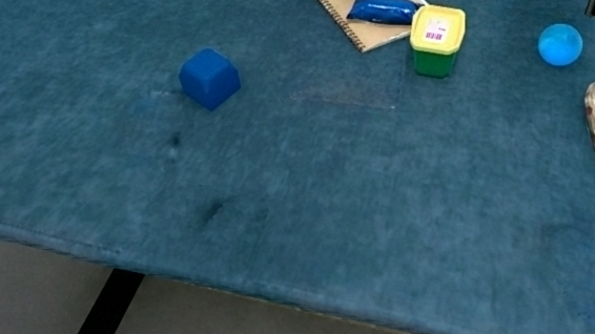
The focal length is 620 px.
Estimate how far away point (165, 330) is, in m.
1.420
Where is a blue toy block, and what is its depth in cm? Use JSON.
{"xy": [219, 82], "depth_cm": 87.7}
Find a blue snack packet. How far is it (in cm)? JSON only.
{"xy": [369, 9], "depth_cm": 99.3}
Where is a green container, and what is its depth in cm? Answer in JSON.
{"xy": [428, 67], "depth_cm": 91.3}
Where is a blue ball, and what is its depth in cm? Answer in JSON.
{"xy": [554, 42], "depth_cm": 90.1}
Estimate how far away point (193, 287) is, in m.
1.491
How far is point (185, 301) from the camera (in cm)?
146.6
